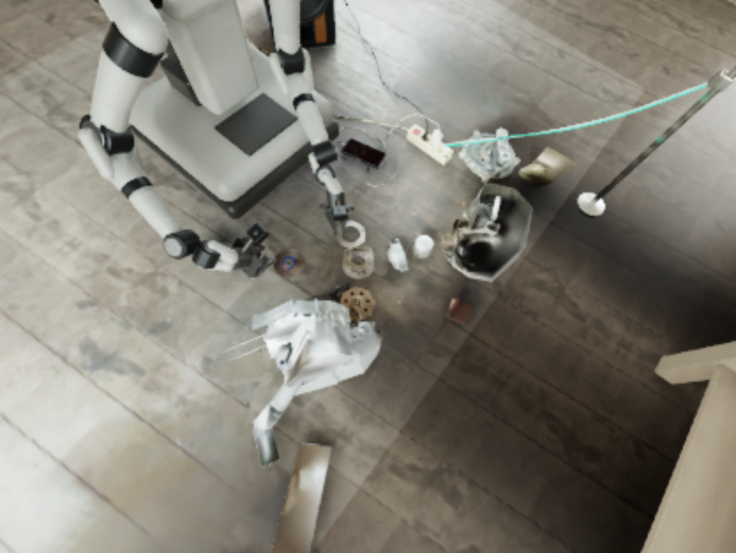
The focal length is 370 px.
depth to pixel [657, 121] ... 1.48 meters
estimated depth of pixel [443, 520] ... 0.93 meters
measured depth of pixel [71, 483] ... 0.95 meters
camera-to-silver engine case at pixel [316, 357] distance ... 0.82 meters
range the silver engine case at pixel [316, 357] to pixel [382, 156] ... 0.82 meters
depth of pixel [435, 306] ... 1.15 meters
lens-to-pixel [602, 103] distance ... 1.51 meters
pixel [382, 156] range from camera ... 1.33 meters
